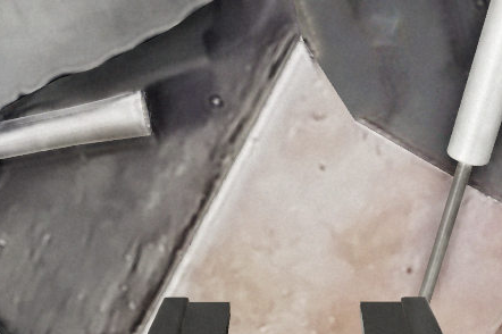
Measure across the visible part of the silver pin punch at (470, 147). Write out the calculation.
Physical size ≈ 1.2 cm
Edges: (449, 141), (490, 154)
Size in pixels = √((490 - 449)² + (154 - 141)²) = 43 px
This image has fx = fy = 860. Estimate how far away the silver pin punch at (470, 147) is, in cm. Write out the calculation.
Distance = focal length × physical size / size in pixels = 860 × 1.2 / 43 = 24.0 cm
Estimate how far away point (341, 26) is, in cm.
23.6
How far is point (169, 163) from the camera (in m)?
0.253
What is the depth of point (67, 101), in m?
0.245
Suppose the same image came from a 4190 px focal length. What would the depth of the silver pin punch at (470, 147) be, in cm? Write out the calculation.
Distance = focal length × physical size / size in pixels = 4190 × 1.2 / 43 = 116.9 cm
